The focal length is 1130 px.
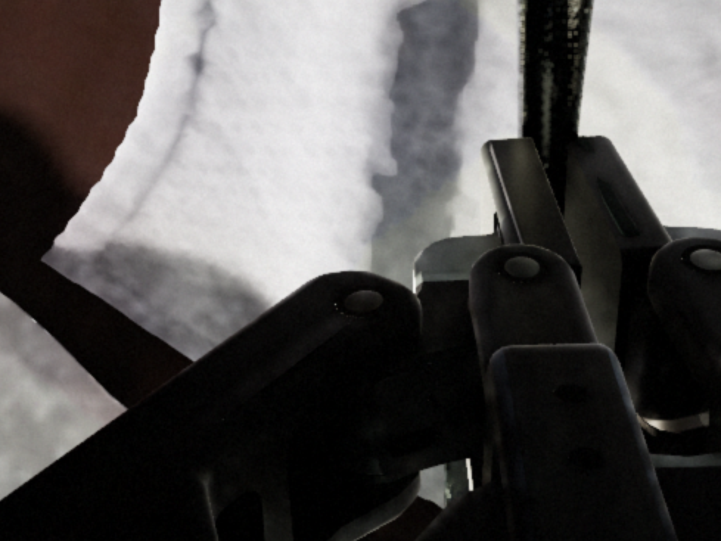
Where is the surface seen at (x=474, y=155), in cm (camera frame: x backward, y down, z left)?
(-23.4, -2.4, -2.3)

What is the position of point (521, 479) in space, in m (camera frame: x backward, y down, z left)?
(-0.090, 0.016, -0.013)

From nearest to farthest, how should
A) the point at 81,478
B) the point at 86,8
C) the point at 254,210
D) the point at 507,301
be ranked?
the point at 81,478 < the point at 507,301 < the point at 86,8 < the point at 254,210

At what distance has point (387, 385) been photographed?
12.0 cm

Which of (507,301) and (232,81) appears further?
(232,81)

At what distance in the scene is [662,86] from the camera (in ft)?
0.74

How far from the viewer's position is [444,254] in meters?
0.14

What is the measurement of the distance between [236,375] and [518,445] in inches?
1.20

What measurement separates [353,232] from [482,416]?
0.11 metres

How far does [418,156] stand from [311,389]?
126mm

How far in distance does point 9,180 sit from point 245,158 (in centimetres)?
5.1

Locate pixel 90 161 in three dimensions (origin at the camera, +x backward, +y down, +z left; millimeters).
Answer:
(-236, -23, 57)

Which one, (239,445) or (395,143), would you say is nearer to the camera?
(239,445)

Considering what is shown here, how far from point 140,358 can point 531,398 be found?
17.8cm

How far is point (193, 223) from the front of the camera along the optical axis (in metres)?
0.24

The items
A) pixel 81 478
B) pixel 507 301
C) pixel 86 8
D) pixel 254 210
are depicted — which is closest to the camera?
pixel 81 478

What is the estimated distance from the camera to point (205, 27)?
21.9 centimetres

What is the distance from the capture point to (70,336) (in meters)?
0.26

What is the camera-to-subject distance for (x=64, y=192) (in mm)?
240

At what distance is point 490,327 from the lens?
0.12 meters

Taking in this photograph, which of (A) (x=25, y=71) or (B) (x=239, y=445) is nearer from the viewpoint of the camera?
(B) (x=239, y=445)

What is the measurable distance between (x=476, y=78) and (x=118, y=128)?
0.07 metres

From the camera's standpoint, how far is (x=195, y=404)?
10.6cm
